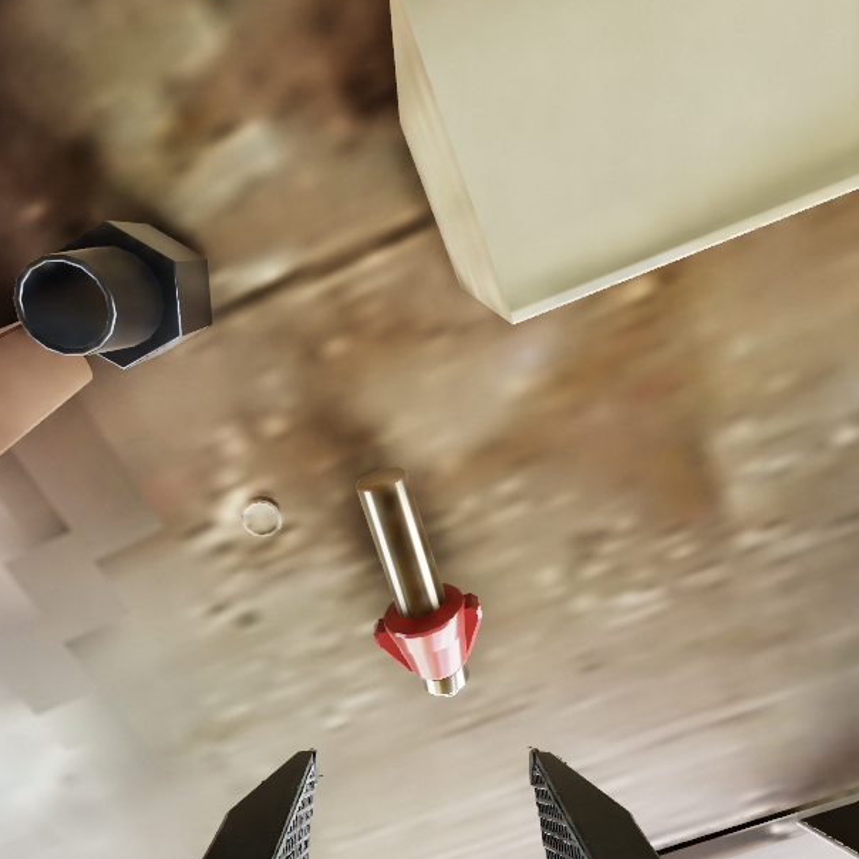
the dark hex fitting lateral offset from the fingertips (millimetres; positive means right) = -43
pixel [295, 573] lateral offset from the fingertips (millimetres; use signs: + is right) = -27
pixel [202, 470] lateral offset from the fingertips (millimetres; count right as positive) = -46
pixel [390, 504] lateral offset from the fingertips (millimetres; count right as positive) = -4
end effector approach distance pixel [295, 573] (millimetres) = 44
